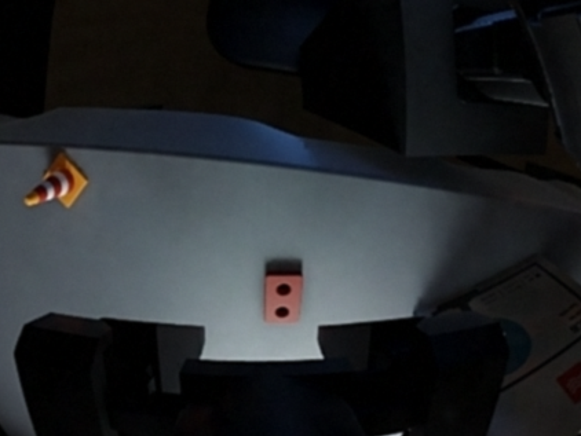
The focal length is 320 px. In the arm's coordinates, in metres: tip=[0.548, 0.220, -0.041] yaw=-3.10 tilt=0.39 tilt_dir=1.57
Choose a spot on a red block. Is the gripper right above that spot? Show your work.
Red block: pixel (276, 296)
Spot straight below the gripper: (261, 292)
Gap right in the image: about 0.010 m
Gap up in the image: about 0.002 m
Image right, in the arm's axes = (cos(yaw), sin(yaw)) = (cos(-3.10), sin(-3.10)) = (-0.999, -0.042)
Image up, in the arm's axes = (-sin(yaw), cos(yaw)) = (0.042, -0.999)
Move = gap right * image right + gap up * image up = 0.010 * (-0.999, -0.042) + 0.002 * (0.042, -0.999) = (-0.010, -0.002) m
Goal = tip + move = (0.548, 0.220) + (-0.010, -0.002) = (0.538, 0.218) m
Length of the move = sqrt((-0.010)^2 + (-0.002)^2) = 0.010 m
Lined up (within 0.02 m)? 0.010 < 0.02, so yes
